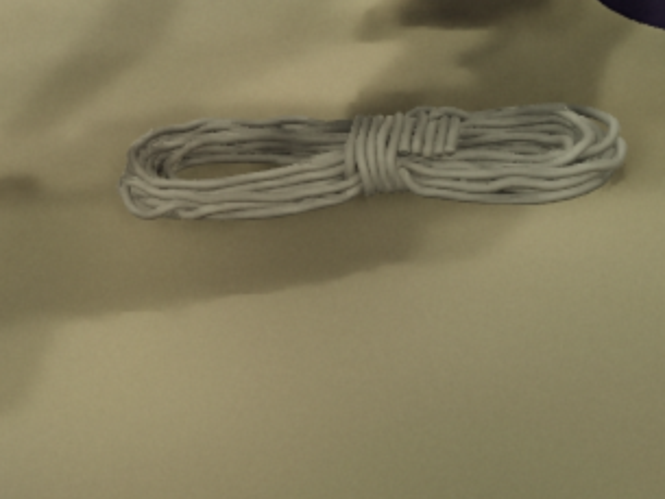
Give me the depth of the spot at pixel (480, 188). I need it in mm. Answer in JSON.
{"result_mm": 295}
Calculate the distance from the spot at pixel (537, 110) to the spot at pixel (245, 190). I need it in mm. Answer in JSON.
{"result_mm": 98}
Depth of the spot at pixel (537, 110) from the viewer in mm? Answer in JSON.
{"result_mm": 317}
